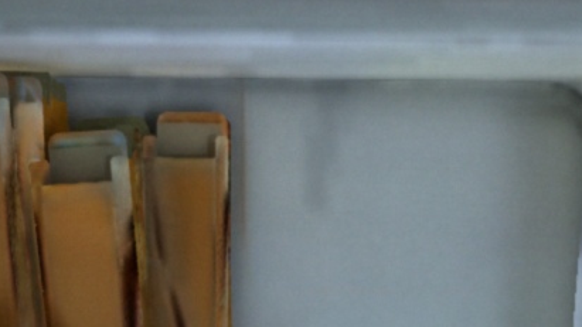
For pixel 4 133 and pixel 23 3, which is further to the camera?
pixel 4 133

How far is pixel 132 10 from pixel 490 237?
6.62 inches

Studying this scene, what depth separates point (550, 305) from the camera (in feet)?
0.90

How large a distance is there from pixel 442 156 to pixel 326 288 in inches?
2.67

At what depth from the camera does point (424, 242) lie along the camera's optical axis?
269 millimetres

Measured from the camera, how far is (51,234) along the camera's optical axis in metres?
0.22

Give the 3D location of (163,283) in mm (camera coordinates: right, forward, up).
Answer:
(-45, 241, -43)

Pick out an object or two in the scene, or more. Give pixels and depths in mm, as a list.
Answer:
- slim orange-brown box (112, 314): 222 mm

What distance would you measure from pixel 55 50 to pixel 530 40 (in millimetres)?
127

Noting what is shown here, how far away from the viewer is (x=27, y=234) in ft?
0.72

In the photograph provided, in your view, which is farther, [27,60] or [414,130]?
[414,130]

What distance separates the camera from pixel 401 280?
270mm

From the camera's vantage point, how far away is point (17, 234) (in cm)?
21.5

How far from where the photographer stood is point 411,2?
17.2cm

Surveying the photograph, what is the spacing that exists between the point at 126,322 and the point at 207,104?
87 mm

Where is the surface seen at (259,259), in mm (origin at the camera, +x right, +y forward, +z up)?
(-12, 267, -38)

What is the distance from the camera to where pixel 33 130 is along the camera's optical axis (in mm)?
218

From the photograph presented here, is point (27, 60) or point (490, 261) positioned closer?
point (27, 60)
